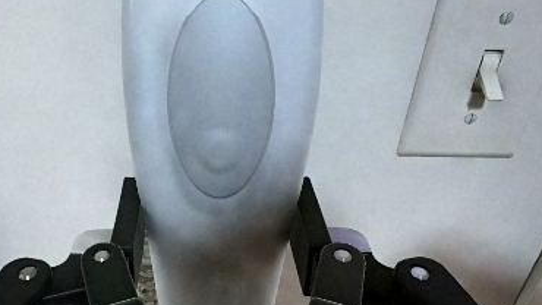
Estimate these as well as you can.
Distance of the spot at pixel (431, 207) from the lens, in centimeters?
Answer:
Approx. 33.6 cm.
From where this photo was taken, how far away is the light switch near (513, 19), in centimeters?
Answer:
Approx. 26.1 cm.
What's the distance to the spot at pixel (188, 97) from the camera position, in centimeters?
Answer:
Approx. 12.1 cm.
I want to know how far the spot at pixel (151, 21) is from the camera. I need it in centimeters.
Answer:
Approx. 11.6 cm.
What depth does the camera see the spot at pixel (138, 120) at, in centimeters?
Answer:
Approx. 12.8 cm.
